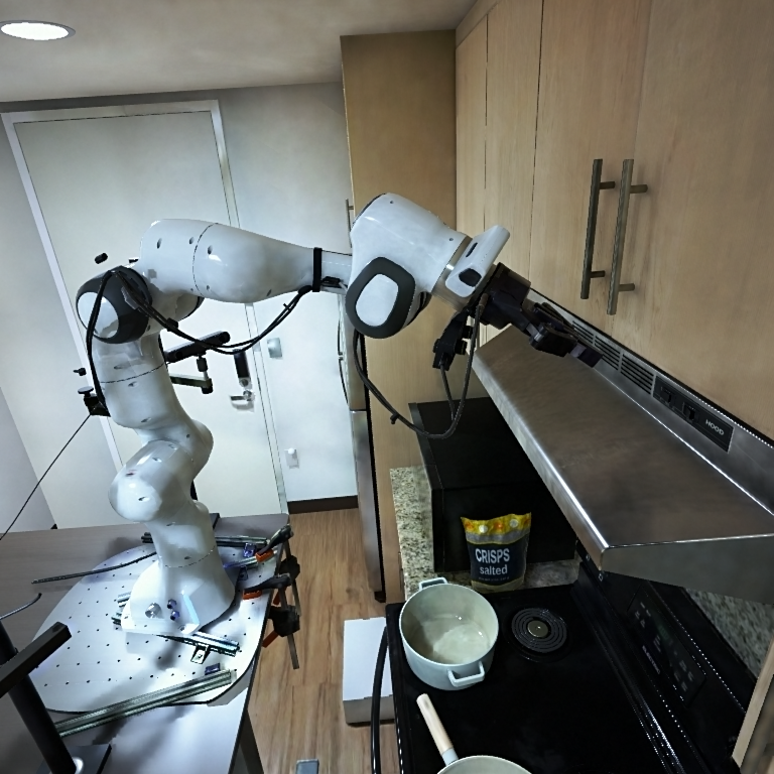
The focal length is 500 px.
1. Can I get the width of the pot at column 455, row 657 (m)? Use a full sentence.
The real width of the pot at column 455, row 657 is roughly 0.24m.
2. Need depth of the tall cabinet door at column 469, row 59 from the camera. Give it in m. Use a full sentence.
The distance between the camera and the tall cabinet door at column 469, row 59 comes out to 1.47m.
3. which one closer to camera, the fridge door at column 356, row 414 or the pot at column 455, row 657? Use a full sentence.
In this photo, of the fridge door at column 356, row 414 and the pot at column 455, row 657, the one closer to the camera is the pot.
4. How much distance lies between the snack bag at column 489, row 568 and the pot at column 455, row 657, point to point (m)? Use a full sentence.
From the snack bag at column 489, row 568 to the pot at column 455, row 657 it is 0.29m.
